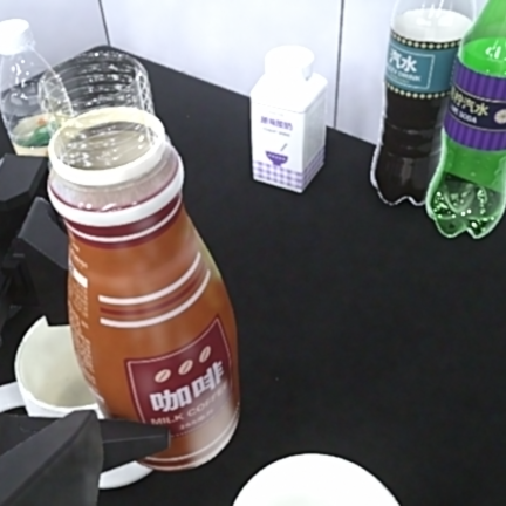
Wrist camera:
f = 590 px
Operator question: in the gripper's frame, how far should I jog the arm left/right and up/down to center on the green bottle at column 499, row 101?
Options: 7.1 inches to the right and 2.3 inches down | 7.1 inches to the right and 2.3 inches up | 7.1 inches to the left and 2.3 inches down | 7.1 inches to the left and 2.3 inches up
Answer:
7.1 inches to the right and 2.3 inches up
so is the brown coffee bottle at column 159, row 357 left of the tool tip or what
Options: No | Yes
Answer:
Yes
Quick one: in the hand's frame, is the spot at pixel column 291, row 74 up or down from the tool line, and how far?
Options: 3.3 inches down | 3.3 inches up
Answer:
3.3 inches up
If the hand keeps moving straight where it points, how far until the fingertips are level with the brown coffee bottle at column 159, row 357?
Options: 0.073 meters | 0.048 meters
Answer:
0.073 meters
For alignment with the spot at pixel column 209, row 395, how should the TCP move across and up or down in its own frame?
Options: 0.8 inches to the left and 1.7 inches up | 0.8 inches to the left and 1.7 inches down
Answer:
0.8 inches to the left and 1.7 inches down
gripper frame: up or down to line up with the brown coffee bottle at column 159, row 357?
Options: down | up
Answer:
down
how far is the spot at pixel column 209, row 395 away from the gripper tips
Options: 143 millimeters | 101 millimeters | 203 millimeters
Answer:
101 millimeters
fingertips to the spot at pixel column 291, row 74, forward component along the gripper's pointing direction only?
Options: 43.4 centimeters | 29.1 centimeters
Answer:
43.4 centimeters
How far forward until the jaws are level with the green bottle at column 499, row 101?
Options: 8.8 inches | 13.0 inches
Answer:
13.0 inches
